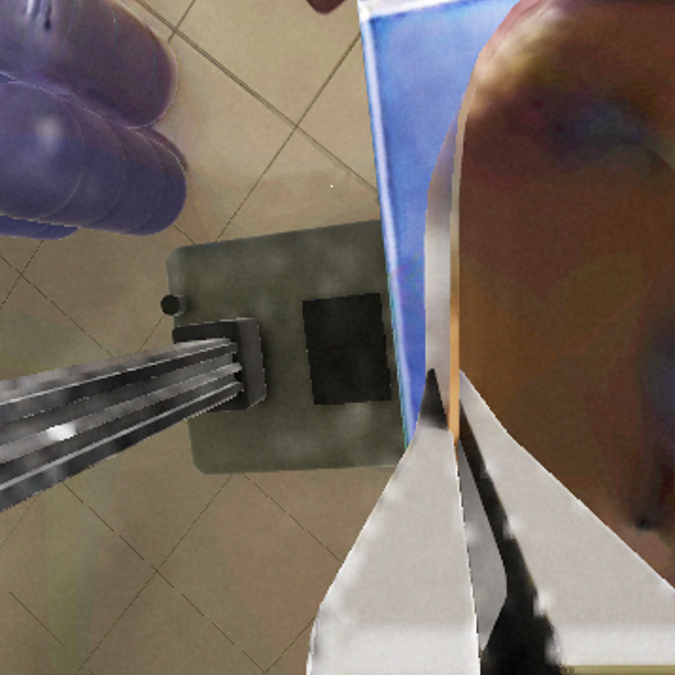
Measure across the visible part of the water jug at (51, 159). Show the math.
Physical span ≈ 22.3 cm
Edges: (24, 219), (77, 104)
Span in pixels = √((77 − 24)² + (219 − 104)²) = 127 px
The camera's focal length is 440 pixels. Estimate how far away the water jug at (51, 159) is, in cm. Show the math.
Distance = focal length × physical span ÷ span in pixels = 440 × 22.3 ÷ 127 = 77.3 cm
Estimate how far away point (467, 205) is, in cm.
16.8
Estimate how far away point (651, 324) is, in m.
0.175
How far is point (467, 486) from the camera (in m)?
0.111
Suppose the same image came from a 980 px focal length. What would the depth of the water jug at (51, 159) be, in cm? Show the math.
Distance = focal length × physical span ÷ span in pixels = 980 × 22.3 ÷ 127 = 172.1 cm
